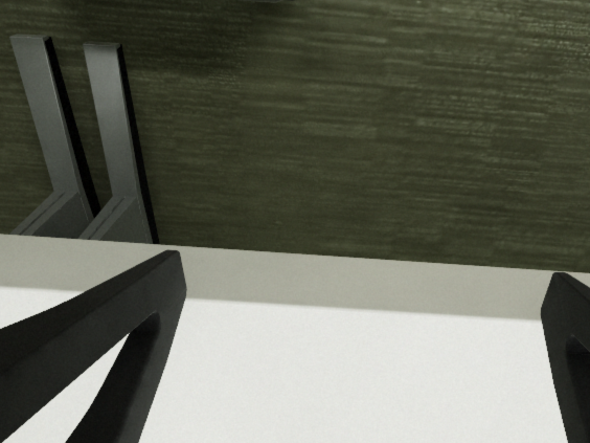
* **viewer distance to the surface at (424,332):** 17.0 cm
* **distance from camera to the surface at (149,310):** 10.5 cm
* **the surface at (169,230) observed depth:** 124.7 cm
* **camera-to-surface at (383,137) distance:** 101.2 cm
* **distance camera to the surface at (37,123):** 105.0 cm
